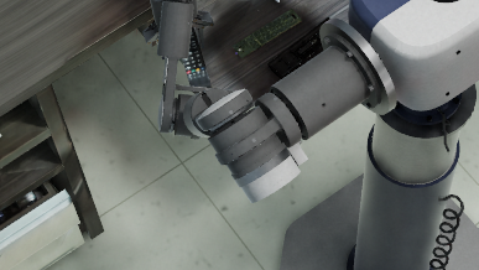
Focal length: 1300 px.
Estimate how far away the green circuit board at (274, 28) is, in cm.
281.4
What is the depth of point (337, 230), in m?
3.29
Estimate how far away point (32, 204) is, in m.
3.02
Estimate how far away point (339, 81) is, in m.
2.03
